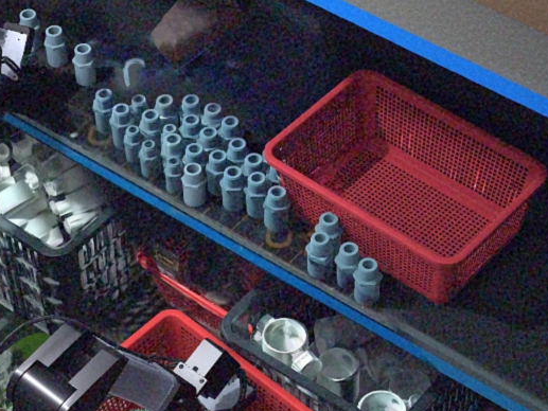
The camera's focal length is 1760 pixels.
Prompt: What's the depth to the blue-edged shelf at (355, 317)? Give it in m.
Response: roughly 2.37 m

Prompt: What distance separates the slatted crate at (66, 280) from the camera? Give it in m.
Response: roughly 2.71 m

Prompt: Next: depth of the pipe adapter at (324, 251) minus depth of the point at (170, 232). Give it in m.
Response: roughly -0.52 m

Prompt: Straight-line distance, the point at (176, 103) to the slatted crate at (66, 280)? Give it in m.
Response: roughly 0.33 m

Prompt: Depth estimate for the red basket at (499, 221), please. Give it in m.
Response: roughly 2.29 m

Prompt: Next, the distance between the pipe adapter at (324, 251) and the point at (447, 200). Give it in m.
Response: roughly 0.23 m

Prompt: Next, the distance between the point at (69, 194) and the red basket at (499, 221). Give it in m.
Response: roughly 0.83 m

